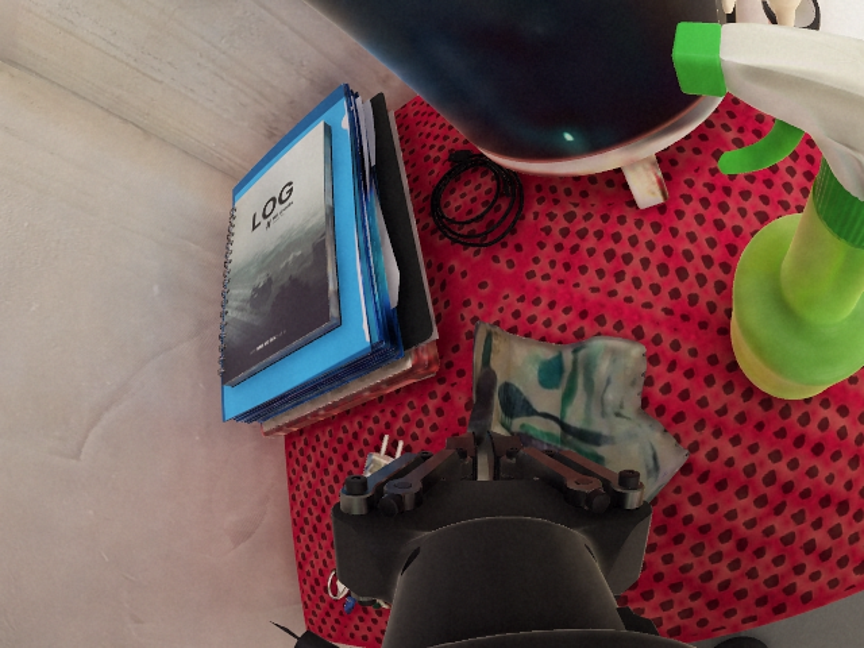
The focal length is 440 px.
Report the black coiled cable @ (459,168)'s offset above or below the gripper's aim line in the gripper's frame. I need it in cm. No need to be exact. 20 centimetres up
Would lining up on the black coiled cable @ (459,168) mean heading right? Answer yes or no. No
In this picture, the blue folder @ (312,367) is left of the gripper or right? Left
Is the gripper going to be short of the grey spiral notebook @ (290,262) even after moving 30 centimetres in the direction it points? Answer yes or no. No
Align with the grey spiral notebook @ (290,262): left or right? Left
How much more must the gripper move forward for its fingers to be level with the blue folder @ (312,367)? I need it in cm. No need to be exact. 10 centimetres
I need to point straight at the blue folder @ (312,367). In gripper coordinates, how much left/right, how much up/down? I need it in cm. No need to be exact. 13 centimetres left, then 2 centimetres up
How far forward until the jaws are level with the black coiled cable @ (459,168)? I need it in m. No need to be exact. 0.18 metres
